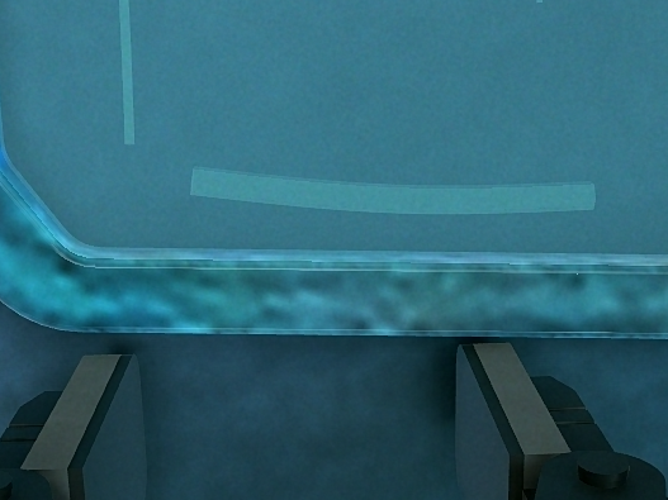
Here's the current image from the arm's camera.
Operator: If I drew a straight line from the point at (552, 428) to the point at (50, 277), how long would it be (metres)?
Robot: Around 0.067m.
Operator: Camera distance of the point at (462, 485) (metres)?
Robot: Around 0.153m.
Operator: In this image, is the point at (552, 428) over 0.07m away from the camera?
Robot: Yes.
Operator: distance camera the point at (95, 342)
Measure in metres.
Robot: Around 0.157m.
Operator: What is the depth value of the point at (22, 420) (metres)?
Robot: Around 0.139m.
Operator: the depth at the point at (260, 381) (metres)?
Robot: Around 0.160m.
